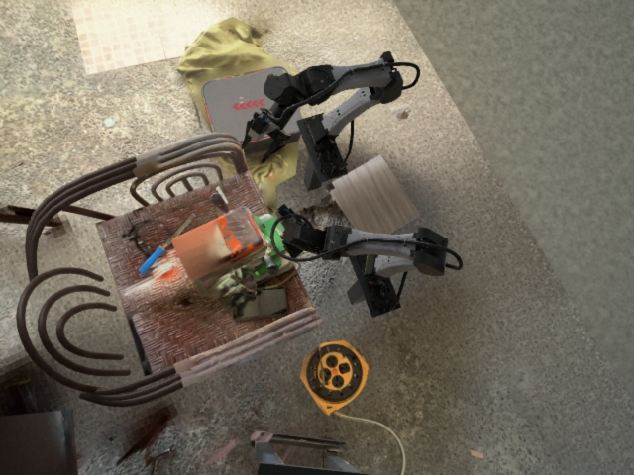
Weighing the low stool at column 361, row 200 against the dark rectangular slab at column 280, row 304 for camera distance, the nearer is the dark rectangular slab.
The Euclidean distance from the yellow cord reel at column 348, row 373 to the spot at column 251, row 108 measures 102cm.
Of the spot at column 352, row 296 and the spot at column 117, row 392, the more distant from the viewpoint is the spot at column 352, row 296.
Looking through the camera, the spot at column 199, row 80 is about 239cm away.
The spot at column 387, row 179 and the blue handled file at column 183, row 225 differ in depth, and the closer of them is the blue handled file at column 183, row 225.
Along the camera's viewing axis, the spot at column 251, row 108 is 227cm out.
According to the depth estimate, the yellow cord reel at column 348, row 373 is 212cm from the camera.
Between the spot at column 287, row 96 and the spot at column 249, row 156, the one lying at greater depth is the spot at column 249, row 156.
